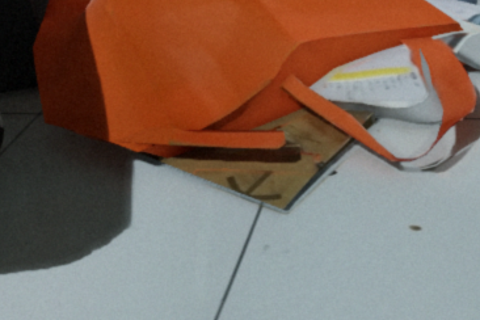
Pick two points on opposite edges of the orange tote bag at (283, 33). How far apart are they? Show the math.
Real size ≈ 43.7 cm
Edge pixels: (39, 31), (433, 35)
Size in pixels = √((433 - 39)² + (35 - 31)²) = 394 px
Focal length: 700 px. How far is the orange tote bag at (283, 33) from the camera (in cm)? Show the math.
Depth = focal length × real size / size in pixels = 700 × 43.7 / 394 = 77.6 cm
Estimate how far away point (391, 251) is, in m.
0.54
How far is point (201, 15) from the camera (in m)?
0.72
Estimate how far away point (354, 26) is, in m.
0.72
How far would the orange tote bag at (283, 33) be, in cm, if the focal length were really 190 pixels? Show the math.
Depth = focal length × real size / size in pixels = 190 × 43.7 / 394 = 21.1 cm
